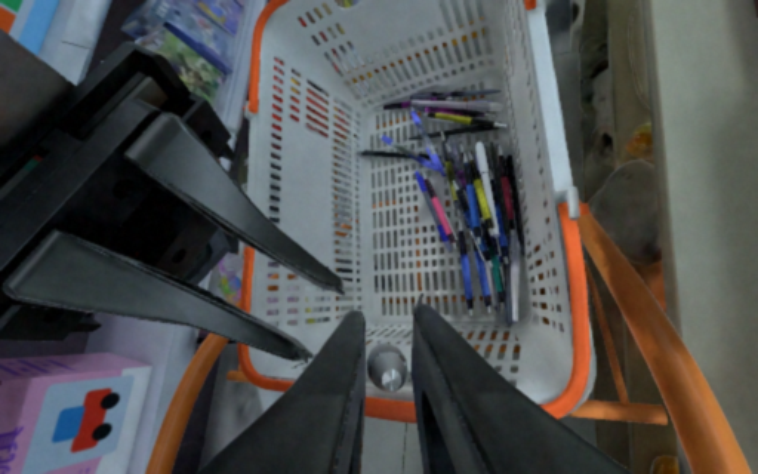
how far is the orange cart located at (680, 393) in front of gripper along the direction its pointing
about 5.9 centimeters
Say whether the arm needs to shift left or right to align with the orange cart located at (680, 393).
right
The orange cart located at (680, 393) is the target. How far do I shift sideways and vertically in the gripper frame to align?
right 16.2 centimeters, then down 10.0 centimeters
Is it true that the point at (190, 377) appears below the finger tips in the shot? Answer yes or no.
yes
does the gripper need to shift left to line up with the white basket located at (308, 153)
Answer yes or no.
yes
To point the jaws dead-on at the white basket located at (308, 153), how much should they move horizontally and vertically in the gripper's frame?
left 10.8 centimeters, then down 4.9 centimeters
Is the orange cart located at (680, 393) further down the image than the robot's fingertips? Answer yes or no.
yes
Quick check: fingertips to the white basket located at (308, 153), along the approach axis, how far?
about 42.9 centimeters
